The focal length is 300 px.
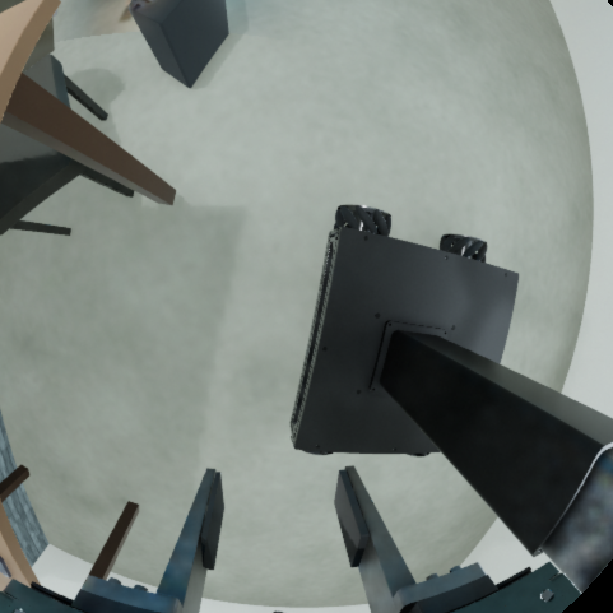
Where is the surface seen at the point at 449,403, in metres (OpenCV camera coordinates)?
(0.223, 0.151, 0.424)

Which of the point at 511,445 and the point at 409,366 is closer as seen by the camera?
the point at 511,445

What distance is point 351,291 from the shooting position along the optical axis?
0.667 metres

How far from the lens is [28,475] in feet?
2.857

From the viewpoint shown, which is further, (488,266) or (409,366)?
(488,266)

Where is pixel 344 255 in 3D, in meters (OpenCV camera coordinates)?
(0.084, -0.110, 0.653)

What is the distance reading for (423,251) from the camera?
678 millimetres

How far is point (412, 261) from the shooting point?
67.7cm

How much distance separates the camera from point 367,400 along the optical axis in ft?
2.344

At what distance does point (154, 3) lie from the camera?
0.407 metres

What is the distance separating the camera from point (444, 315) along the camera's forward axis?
0.710 metres

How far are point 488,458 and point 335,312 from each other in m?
0.437

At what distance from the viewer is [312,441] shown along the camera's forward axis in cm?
71.3

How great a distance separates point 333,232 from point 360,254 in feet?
0.333

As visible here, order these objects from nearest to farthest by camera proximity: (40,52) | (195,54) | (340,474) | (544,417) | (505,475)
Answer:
1. (340,474)
2. (544,417)
3. (505,475)
4. (40,52)
5. (195,54)

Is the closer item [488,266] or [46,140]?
[46,140]

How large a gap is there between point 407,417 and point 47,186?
3.353ft

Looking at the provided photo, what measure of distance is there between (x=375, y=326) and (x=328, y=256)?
0.206 m

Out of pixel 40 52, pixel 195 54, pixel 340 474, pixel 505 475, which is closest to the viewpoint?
pixel 340 474

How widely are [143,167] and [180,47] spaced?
1.304ft

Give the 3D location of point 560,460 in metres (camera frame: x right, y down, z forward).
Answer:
(0.258, 0.157, 0.205)

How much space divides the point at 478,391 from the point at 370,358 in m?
0.344

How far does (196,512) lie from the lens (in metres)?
0.089
